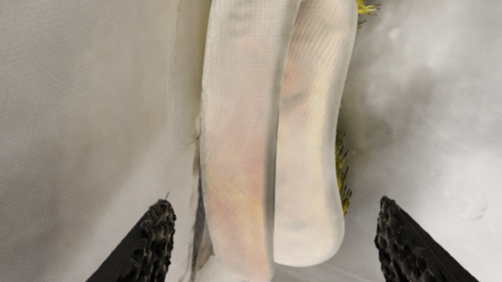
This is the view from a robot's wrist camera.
Operator: Along the direction of approach, how far does the spot at pixel [477, 168] lie ahead of the tips? I need it in meters. A rough figure will do. Tell me briefly.
Robot: About 0.03 m along the axis.
Operator: Does the spot at pixel [477, 168] lie left or right of the jaws? Tell me briefly.
Robot: Right, as far as I can tell.
Operator: tool tip to the white scrub brush, distance please
I need it in meters. A rough figure will do. Tell me briefly.
Robot: 0.05 m.
Operator: Tell me the sideways offset of the spot at pixel [218, 128] relative to the end effector. I need it in meters. A rough figure will do. Tell me briefly.
Robot: Around 0.02 m left.
